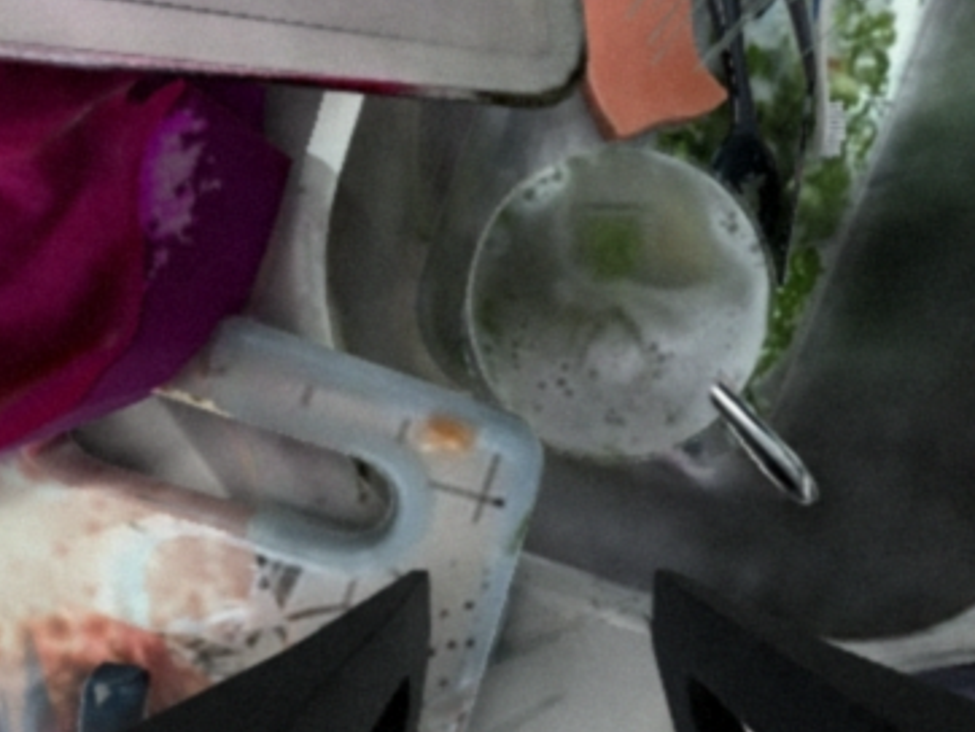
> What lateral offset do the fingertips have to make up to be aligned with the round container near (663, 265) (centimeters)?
right by 8.0
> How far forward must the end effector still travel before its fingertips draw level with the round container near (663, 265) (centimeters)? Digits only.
17.6
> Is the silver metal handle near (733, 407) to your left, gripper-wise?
no
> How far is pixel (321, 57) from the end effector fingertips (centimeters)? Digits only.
10.9
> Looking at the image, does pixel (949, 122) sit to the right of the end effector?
yes
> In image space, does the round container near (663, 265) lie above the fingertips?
yes
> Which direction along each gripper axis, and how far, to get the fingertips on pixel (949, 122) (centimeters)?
right by 26.6, then up by 15.9, then forward by 21.3
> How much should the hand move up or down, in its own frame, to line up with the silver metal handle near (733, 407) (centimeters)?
down by 1.1
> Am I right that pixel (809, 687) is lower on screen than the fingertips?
yes
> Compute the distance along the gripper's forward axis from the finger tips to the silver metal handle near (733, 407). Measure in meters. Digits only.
0.172
